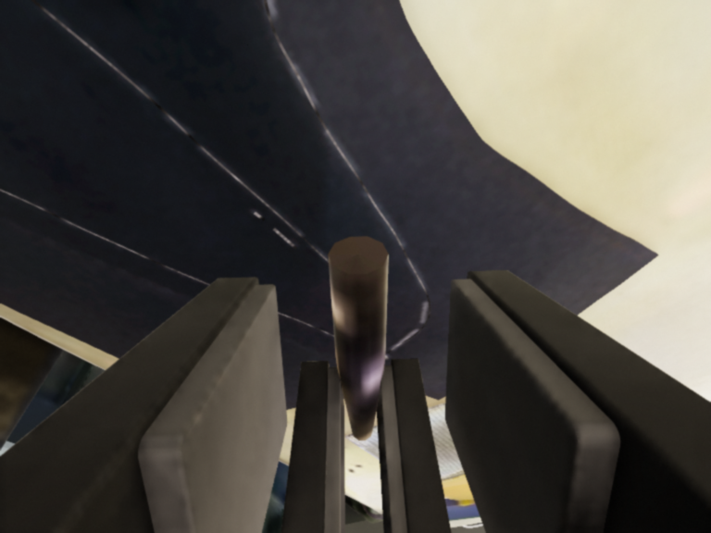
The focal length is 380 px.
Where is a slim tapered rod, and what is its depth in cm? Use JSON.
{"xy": [355, 343], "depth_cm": 7.6}
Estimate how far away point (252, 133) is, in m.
0.167
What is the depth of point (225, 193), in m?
0.187
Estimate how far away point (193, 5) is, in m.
0.135
